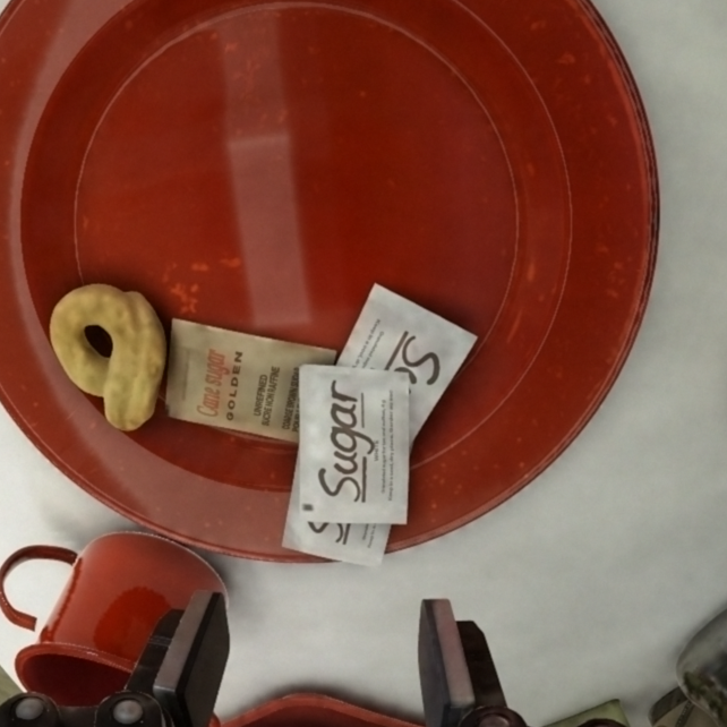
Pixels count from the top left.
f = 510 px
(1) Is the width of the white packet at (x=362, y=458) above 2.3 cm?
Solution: yes
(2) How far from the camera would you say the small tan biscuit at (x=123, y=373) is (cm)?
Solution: 16.3 cm
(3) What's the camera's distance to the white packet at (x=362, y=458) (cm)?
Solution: 18.1 cm
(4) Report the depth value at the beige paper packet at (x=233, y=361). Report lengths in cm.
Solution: 18.3 cm
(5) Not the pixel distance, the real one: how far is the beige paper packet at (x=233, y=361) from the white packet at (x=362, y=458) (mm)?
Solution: 59 mm
